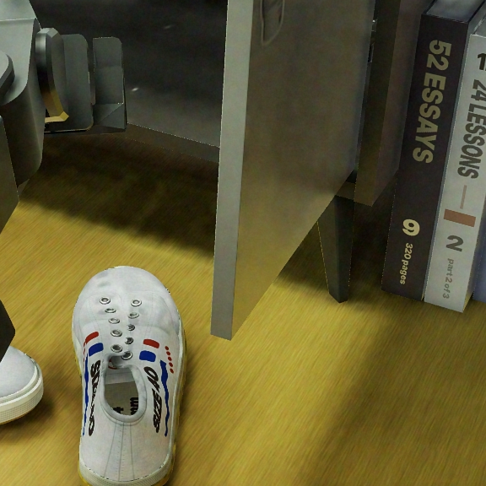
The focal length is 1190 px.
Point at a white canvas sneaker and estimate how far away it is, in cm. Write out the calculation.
Location: (137, 360)
Endpoints: (79, 375), (185, 375)
Apparent size = 185 - 79 = 106 px
Real size ~ 8.4 cm
Distance = focal length * real size / apparent size = 1190 * 8.4 / 106 = 94.3 cm
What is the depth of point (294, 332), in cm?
103.9
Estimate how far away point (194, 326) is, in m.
1.039
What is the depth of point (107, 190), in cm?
122.3
